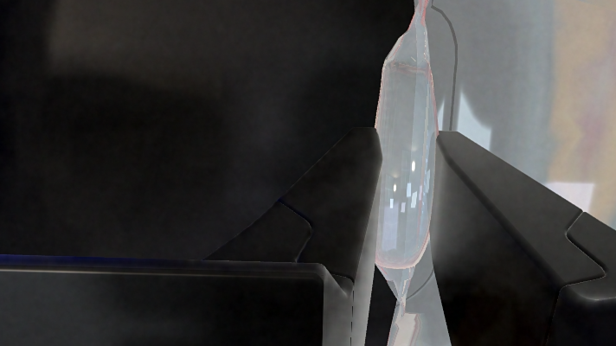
(1) Does the camera see the point at <511, 235> at a greater distance than the point at <350, 87>? (Y/N)
Solution: N
(2) Say the depth of the point at <54, 41>. Use centimeters. No need to be exact.
Solution: 11 centimeters
(3) Quick one: depth of the point at <154, 89>, in centimeters? No need to be exact.
Solution: 12 centimeters
(4) Find the depth of the point at <144, 197>. Use centimeters. No need to be exact.
Solution: 12 centimeters
(5) From the camera, how far is the point at <95, 59>, in centimeters? No need to be exact.
Solution: 11 centimeters
(6) Guess how far the point at <237, 219> is from the lens. Use centimeters. No need to be exact.
Solution: 13 centimeters
